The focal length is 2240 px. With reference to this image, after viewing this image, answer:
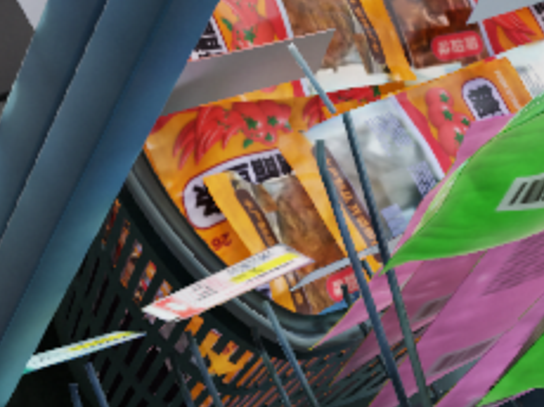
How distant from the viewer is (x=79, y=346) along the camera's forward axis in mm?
1334

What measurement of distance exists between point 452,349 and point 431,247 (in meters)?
0.268

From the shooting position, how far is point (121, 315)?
1699 millimetres

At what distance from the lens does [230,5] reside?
161.8 cm

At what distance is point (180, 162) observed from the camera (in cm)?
157.4

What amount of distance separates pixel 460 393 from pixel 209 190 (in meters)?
0.428

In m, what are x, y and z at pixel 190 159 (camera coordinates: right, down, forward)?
(-0.057, -0.031, 1.577)

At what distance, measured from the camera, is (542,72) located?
173.9 centimetres

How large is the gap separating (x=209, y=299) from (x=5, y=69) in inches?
19.59

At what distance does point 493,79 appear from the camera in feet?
5.636

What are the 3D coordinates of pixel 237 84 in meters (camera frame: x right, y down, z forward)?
(-0.016, -0.056, 1.050)

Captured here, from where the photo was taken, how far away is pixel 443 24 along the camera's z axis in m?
1.736

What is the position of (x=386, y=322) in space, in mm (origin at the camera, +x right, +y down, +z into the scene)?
(62, 65, 1213)

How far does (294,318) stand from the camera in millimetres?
1503

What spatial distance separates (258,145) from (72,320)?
28.9cm

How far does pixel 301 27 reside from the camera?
1.637m
